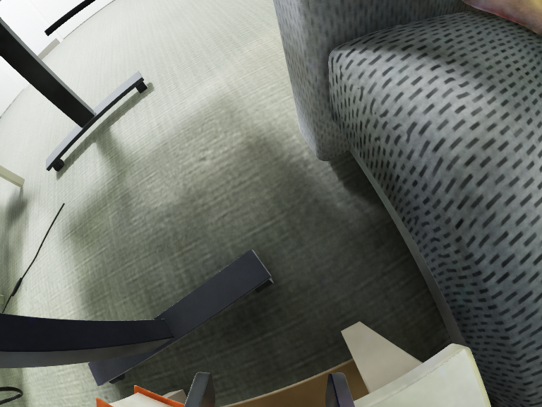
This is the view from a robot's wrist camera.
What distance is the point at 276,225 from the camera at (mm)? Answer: 626 millimetres
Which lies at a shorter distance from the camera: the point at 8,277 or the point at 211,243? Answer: the point at 211,243
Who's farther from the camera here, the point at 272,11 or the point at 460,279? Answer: the point at 272,11
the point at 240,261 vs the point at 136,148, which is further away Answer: the point at 136,148
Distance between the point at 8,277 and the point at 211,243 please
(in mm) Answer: 1222 millimetres
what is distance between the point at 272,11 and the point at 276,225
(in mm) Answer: 1018 millimetres
